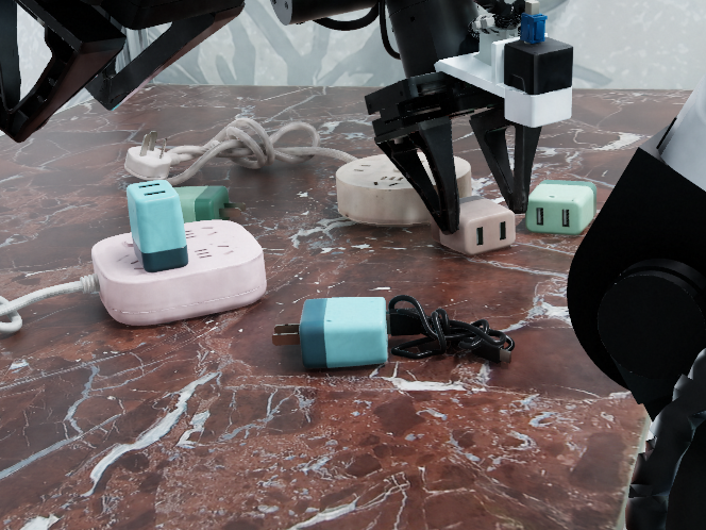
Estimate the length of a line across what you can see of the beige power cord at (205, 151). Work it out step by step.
Physical span: about 16.6 cm
Edges: (124, 164), (318, 135)
Apparent span = sqrt((318 - 124)^2 + (164 - 135)^2) = 196 px
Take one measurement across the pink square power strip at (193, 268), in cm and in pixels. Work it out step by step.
Physical span: about 11.1 cm
Edges: (83, 288), (263, 257)
Apparent span = sqrt((263 - 83)^2 + (288 - 257)^2) = 183 px
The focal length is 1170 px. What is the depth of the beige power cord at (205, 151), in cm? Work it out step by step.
Distance = focal length * physical span / apparent span = 1170 * 16.6 / 196 = 99.1 cm
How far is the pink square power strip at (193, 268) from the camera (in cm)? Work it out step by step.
Distance = focal length * physical span / apparent span = 1170 * 11.1 / 183 = 71.0 cm
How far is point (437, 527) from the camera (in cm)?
47.5
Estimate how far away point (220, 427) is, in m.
0.567
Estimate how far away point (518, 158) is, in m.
0.777
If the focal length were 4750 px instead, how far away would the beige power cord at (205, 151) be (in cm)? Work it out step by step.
Distance = focal length * physical span / apparent span = 4750 * 16.6 / 196 = 402.3 cm
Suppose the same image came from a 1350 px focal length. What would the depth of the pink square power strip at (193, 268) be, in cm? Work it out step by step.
Distance = focal length * physical span / apparent span = 1350 * 11.1 / 183 = 81.9 cm
